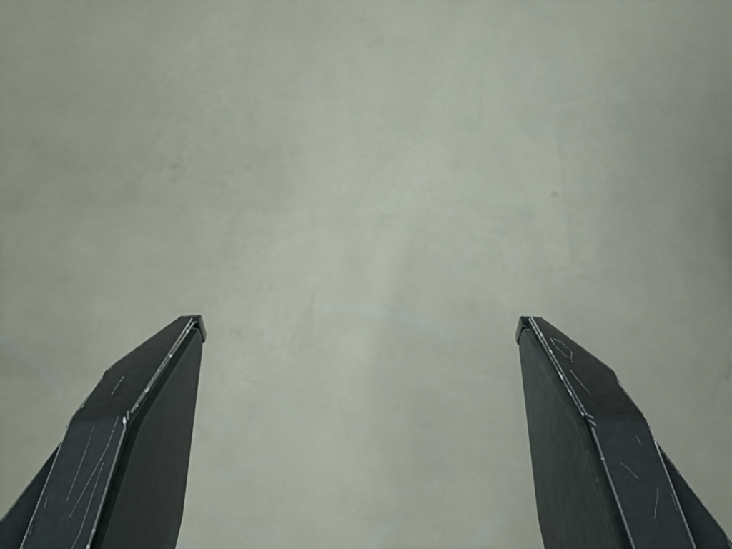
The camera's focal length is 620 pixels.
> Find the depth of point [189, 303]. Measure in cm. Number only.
20.0
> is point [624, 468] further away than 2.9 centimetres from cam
yes
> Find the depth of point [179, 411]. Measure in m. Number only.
0.094
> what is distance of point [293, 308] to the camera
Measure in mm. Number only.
199
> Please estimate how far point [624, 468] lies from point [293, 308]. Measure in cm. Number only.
13.8
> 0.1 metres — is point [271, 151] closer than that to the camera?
no
